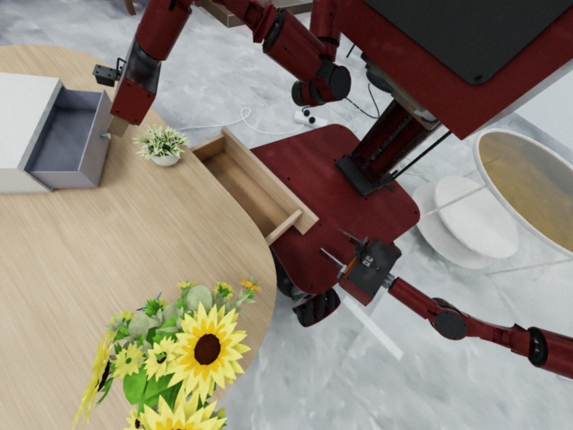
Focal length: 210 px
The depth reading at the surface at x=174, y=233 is 424 millimeters.
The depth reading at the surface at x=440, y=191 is 1104 millimeters.
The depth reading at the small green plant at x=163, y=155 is 446 millimeters.
